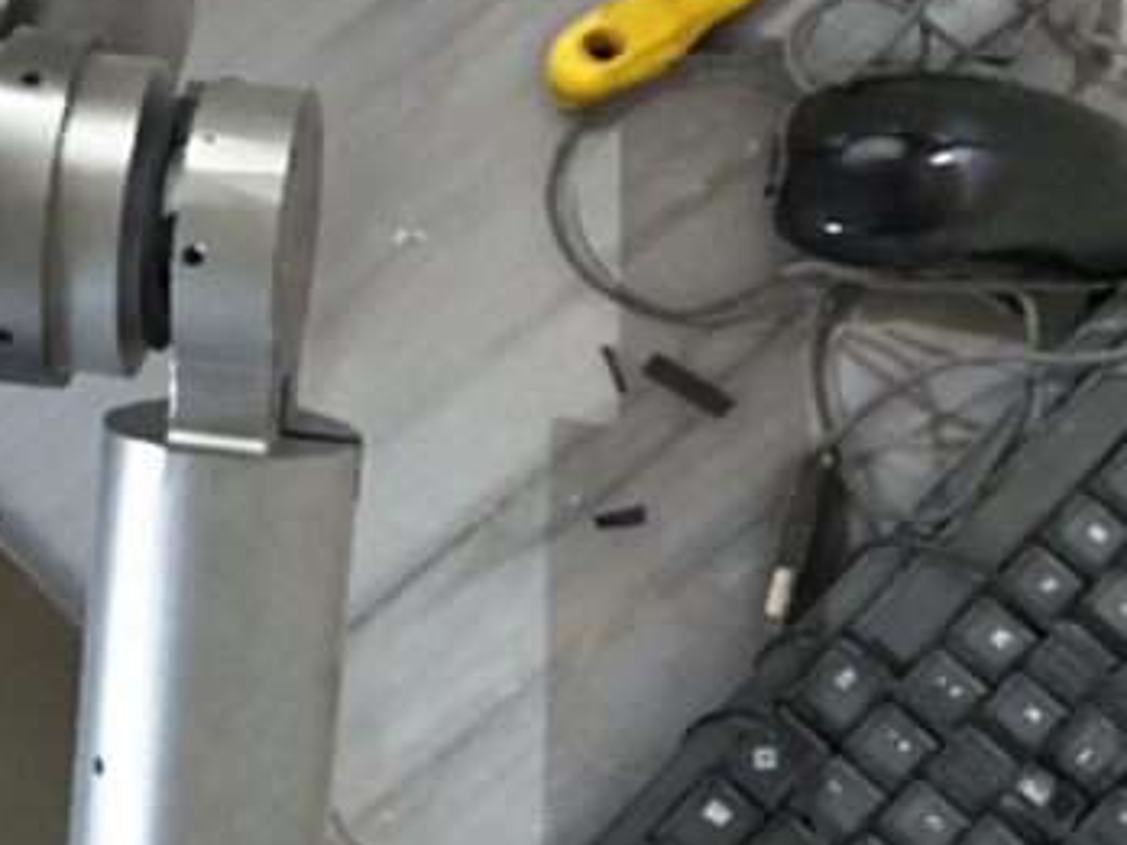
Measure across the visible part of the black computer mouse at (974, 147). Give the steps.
Real size ≈ 5.2 cm
Endpoints: (962, 274), (981, 75)
Size in pixels = √((981 - 962)² + (274 - 75)²) = 200 px
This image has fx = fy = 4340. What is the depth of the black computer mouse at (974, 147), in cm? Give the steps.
Depth = focal length · real size / size in pixels = 4340 · 5.2 / 200 = 112.8 cm
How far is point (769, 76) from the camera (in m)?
1.14
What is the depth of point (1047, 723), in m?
1.05
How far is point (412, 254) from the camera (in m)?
1.10
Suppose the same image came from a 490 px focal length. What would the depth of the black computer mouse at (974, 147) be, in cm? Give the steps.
Depth = focal length · real size / size in pixels = 490 · 5.2 / 200 = 12.7 cm
